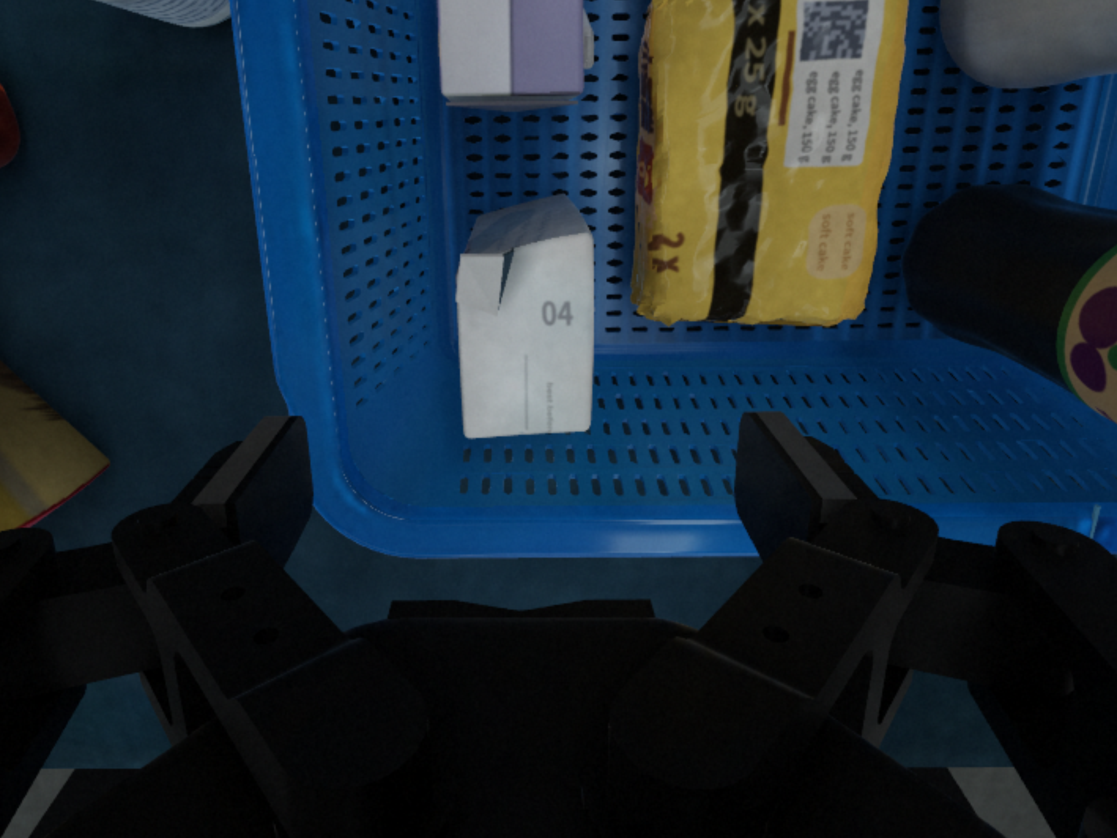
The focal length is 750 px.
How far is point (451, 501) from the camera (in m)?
0.261
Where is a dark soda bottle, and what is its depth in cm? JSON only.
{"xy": [1086, 296], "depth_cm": 21.2}
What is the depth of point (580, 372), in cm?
22.8
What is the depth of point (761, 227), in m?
0.268
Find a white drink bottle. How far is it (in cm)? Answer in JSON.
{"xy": [1007, 16], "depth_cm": 25.4}
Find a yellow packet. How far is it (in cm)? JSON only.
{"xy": [747, 170], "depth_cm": 26.3}
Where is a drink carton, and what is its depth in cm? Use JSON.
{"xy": [525, 18], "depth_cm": 21.5}
